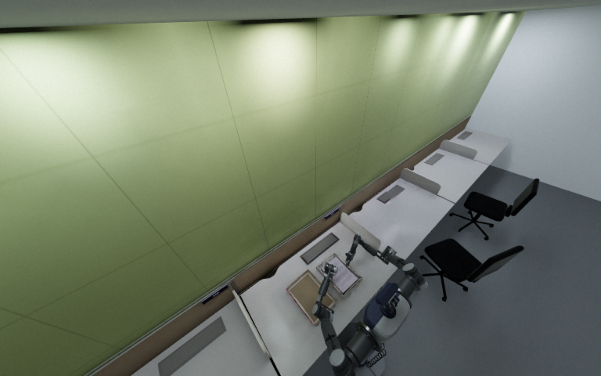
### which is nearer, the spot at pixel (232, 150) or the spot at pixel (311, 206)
The spot at pixel (232, 150)

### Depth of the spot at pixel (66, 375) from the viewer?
Approximately 115.6 centimeters

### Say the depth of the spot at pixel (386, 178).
Approximately 278.3 centimeters

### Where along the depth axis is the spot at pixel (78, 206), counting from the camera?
Approximately 80.9 centimeters

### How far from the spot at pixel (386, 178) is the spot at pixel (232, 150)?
Approximately 234.5 centimeters

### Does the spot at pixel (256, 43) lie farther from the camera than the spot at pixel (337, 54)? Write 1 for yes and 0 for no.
0

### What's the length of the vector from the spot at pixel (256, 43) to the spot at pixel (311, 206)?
Approximately 140.1 centimeters

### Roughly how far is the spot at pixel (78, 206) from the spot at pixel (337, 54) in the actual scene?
Approximately 159.0 centimeters

